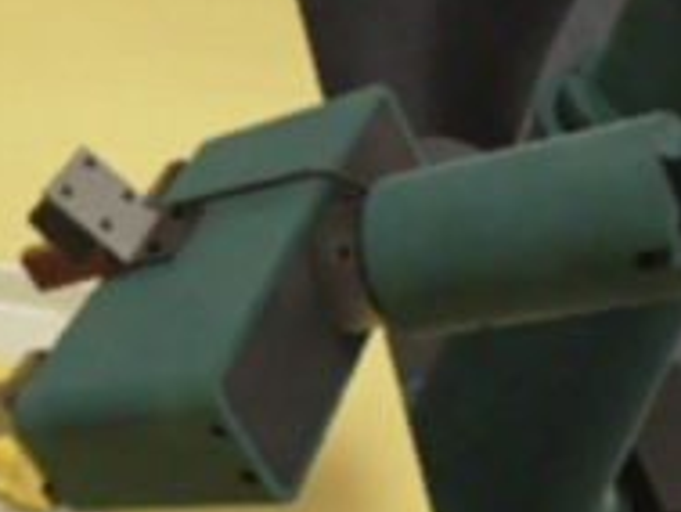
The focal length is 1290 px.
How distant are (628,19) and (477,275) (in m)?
0.527

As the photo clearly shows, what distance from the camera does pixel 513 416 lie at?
38.86 inches

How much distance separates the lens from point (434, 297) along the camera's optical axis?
349mm

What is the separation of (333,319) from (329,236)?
0.024 meters

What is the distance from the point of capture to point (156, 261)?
0.388m

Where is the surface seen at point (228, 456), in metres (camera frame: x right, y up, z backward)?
(-0.029, -0.051, -0.331)

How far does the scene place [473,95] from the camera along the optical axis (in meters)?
1.907

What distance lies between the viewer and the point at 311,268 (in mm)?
369

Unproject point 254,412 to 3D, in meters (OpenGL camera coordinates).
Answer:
(-0.022, -0.040, -0.333)

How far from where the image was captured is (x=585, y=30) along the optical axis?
229.8cm

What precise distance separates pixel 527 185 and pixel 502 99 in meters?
1.581

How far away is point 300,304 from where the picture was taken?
362mm

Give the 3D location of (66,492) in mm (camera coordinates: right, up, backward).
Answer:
(-78, -67, -366)

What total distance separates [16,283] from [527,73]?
1392 millimetres

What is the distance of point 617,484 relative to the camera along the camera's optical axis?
1194mm

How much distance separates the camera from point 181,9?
2.457 feet
